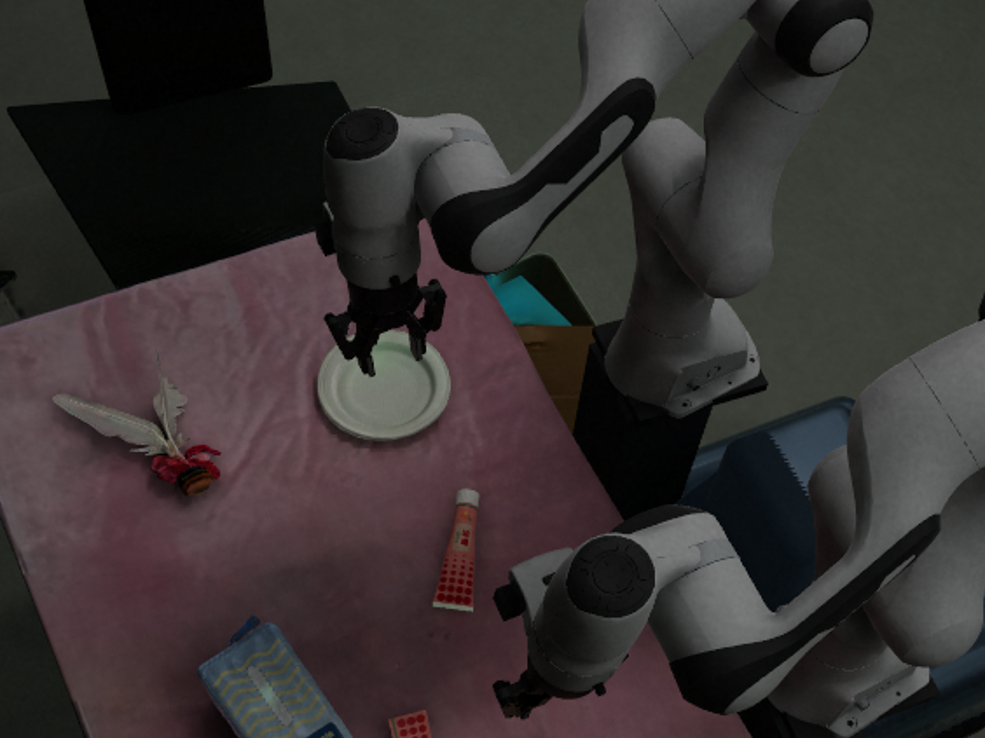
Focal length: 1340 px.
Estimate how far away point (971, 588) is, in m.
1.33
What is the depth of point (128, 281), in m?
2.25
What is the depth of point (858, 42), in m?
1.32
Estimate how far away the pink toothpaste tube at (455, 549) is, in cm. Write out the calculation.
Actual size ≈ 13.9 cm
Endpoints: (453, 608), (457, 504)
Size in the image = sqrt((457 - 453)^2 + (608 - 504)^2) = 104 px
Distance from the camera = focal length * actual size / size in the image = 1340 * 13.9 / 104 = 179.1 cm
